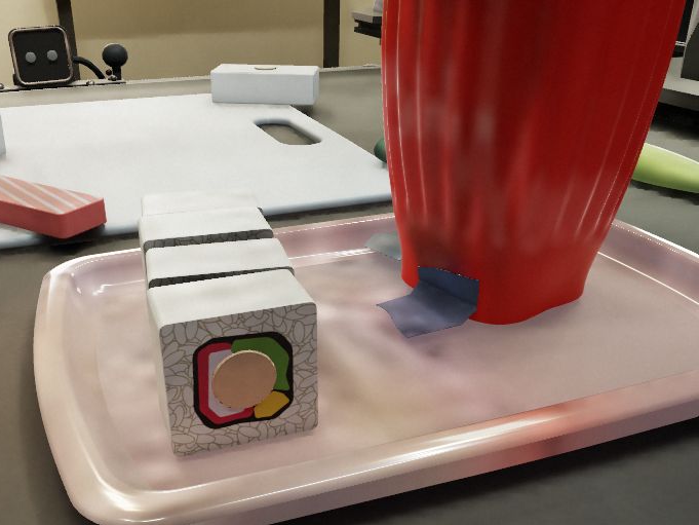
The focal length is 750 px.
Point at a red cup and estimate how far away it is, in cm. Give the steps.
Pixel: (543, 187)
Edges: (386, 156), (632, 175)
Size in pixels = sqrt((632 - 386)**2 + (175 - 156)**2) = 247 px
Real size ~ 7.4 cm
Depth = focal length * real size / size in pixels = 750 * 7.4 / 247 = 22.5 cm
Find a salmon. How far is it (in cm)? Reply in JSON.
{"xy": [44, 203], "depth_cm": 30.9}
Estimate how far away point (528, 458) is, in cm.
18.3
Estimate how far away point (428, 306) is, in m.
0.250
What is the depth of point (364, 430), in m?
0.194
